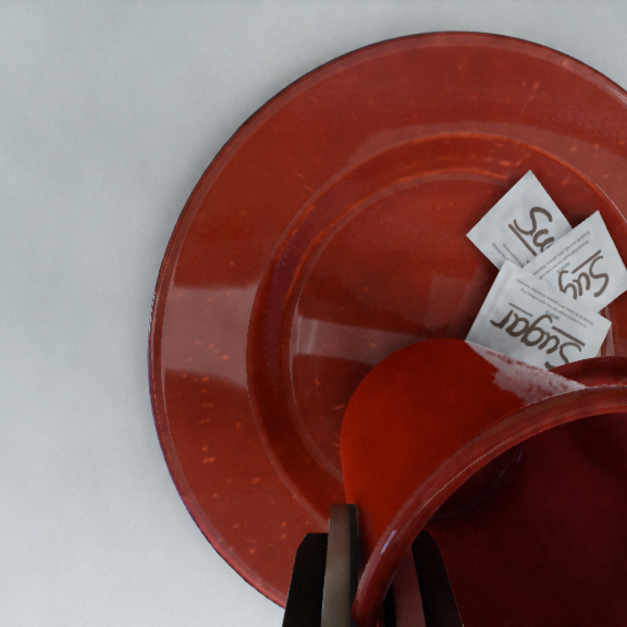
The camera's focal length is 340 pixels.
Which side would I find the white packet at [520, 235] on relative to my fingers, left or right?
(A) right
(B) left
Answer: (A)
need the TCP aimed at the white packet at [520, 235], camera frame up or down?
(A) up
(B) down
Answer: (A)
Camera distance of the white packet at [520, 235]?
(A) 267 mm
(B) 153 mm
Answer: (B)
